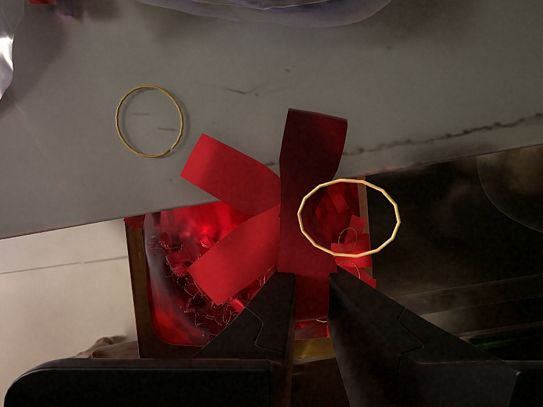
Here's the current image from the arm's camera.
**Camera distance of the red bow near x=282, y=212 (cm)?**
9.9 cm.

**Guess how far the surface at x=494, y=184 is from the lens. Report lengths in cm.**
60.0 cm.

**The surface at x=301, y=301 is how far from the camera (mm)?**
96 mm.

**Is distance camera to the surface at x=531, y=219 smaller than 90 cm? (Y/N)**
Y.

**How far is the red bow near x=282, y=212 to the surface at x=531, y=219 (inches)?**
25.4 in.

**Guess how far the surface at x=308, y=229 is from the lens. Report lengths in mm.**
98 mm.

